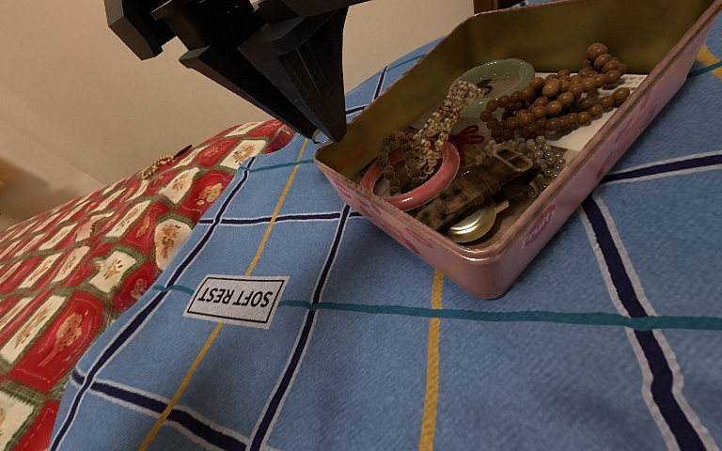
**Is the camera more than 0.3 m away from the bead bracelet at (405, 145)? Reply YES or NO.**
NO

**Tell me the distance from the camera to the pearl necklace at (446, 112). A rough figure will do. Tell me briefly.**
About 0.20 m.

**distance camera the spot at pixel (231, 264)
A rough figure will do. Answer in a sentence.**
I'd say 0.24 m.

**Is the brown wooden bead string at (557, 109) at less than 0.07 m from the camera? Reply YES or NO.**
NO

